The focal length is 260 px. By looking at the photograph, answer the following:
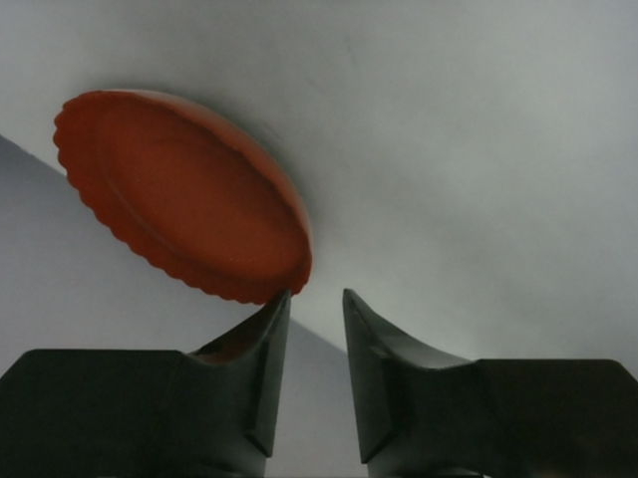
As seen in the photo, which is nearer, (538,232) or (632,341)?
(538,232)

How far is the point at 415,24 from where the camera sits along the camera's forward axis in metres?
0.09

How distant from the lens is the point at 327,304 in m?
0.24

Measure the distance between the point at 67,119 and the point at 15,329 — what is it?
0.666 feet

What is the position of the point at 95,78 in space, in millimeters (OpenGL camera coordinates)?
(-122, 88, -143)

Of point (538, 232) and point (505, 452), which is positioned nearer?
point (505, 452)

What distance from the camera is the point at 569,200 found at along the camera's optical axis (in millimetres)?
117

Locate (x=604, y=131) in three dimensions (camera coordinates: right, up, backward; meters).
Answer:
(0.104, 0.039, -0.096)

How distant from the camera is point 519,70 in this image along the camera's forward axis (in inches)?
3.59

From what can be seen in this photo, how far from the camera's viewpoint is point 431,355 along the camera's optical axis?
2.65 inches

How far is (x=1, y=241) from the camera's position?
24.1 cm

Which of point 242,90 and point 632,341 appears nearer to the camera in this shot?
point 242,90

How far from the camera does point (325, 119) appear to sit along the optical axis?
12.3 cm

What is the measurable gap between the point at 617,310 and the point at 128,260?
408 millimetres

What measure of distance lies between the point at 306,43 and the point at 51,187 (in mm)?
331

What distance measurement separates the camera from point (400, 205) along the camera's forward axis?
0.14 m

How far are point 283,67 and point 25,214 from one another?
31.4cm

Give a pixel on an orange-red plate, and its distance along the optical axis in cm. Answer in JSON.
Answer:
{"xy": [204, 174], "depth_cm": 16.7}
